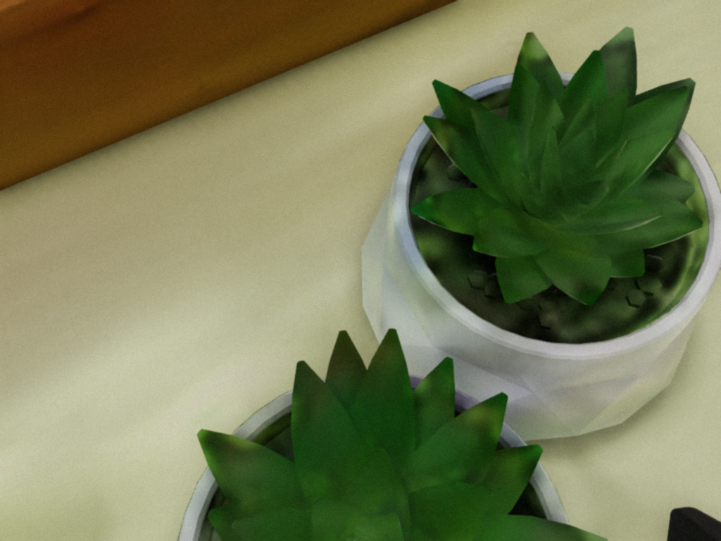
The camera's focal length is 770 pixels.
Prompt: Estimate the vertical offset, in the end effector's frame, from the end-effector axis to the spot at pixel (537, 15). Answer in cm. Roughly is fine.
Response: up by 6

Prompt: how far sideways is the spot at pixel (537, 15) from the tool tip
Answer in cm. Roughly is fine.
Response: right by 5

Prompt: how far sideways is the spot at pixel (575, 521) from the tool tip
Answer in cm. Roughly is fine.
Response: right by 4

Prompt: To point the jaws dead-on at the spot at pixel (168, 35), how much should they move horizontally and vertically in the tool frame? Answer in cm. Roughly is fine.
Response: left by 4; up by 6

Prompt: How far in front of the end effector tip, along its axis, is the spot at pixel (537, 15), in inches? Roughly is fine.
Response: 5

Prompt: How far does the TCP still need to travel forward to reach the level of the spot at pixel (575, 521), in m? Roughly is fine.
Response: 0.03

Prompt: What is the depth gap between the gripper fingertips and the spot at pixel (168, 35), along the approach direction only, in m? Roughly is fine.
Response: 0.09

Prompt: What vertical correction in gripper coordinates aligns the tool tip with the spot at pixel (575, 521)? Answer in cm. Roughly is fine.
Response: down by 2

